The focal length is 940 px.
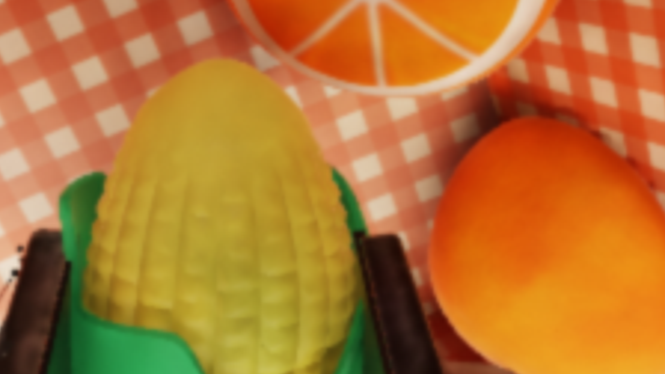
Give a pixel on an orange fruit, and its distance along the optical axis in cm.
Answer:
(618, 286), 16.9 cm

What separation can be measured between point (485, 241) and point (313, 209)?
0.206 feet

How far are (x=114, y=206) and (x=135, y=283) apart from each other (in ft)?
0.035

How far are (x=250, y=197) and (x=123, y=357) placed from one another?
0.088 ft

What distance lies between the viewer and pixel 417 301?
126 millimetres

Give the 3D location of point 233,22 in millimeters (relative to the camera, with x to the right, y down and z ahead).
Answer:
(-19, -31, 176)

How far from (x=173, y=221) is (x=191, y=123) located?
13 millimetres

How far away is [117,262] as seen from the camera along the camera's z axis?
120 mm

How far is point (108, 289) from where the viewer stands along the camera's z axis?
0.124 m

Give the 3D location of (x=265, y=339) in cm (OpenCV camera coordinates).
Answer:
(-0.9, 2.0, 12.1)

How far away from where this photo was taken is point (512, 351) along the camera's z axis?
0.602 feet

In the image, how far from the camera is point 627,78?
0.538 ft

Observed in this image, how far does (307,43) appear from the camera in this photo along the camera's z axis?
0.158 m

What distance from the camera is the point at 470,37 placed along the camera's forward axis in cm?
15.2

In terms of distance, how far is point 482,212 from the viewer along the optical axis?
0.180 metres
